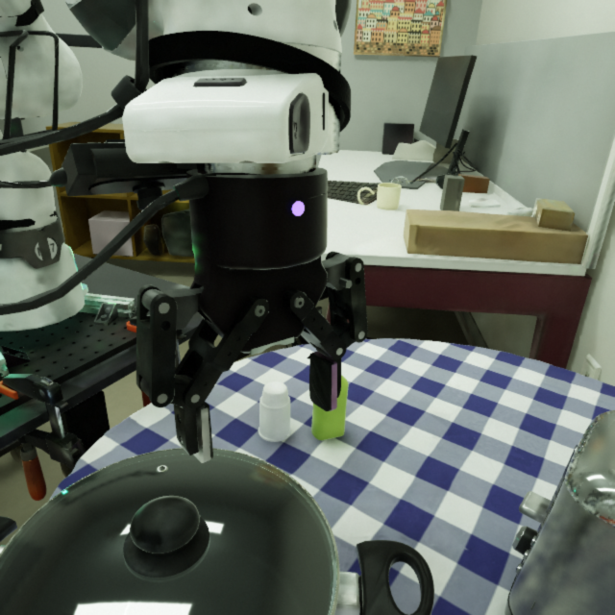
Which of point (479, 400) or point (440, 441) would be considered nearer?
point (440, 441)

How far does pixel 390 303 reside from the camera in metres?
1.41

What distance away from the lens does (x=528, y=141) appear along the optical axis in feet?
5.86

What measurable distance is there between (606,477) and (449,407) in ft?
1.26

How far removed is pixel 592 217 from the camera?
130.2 centimetres

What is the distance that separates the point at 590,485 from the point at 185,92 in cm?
36.3

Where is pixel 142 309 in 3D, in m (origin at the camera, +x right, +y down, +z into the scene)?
(-0.084, 0.001, 0.261)

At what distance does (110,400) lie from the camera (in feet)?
6.49

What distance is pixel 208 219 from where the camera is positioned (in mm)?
251

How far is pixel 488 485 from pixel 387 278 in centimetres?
82.8

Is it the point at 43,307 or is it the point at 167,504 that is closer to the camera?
the point at 167,504

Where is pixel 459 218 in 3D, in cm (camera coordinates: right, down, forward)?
(42.1, -24.6, 141.5)

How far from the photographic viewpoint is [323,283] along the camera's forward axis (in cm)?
30.7

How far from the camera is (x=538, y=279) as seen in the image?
4.443 ft

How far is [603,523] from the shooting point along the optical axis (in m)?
0.35

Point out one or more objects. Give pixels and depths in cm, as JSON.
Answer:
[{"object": "long cardboard box", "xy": [484, 238], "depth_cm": 134.3}, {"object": "small box", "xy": [561, 210], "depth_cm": 134.1}, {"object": "white bottle", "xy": [274, 423], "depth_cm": 65.3}, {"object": "grey box", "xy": [448, 198], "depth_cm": 177.1}, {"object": "computer screen", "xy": [455, 111], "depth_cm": 201.9}]

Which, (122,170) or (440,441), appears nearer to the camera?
(122,170)

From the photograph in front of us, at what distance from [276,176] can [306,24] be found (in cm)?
6.5
